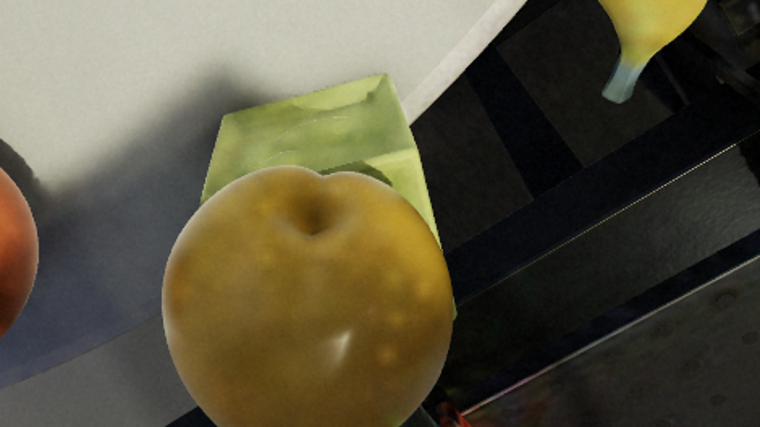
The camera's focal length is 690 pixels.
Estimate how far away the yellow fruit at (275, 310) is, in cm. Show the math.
True size ≈ 5.6 cm
Opposite edges: (162, 310), (452, 310)
Size in pixels = 452 - 162 = 290 px
Depth = focal length · true size / size in pixels = 690 · 5.6 / 290 = 13.3 cm
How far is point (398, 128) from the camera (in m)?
0.170
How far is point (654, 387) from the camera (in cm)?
30.3
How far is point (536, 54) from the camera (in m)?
1.304
